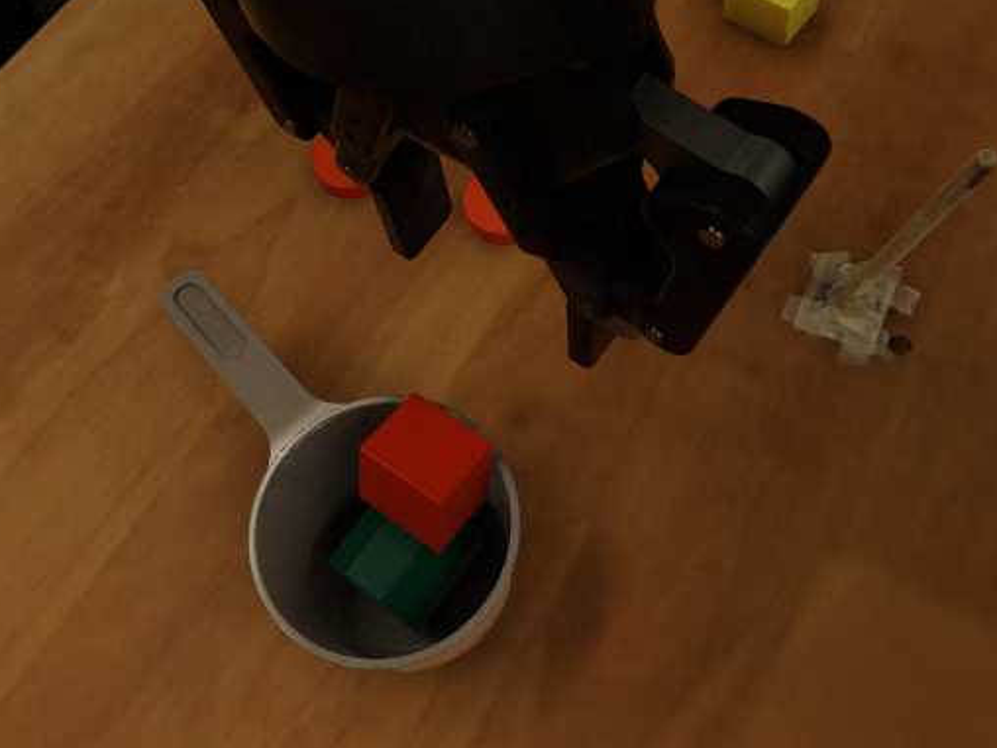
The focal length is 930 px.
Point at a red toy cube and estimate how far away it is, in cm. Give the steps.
Location: (424, 450)
Endpoints: (390, 518), (461, 420)
Span in the image = √((461 − 390)² + (518 − 420)²) = 121 px
True span ≈ 4.1 cm
Depth = focal length × true span ÷ span in the image = 930 × 4.1 ÷ 121 = 31.5 cm
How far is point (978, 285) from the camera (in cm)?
37.2
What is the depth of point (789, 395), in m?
0.360
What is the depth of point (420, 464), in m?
0.284
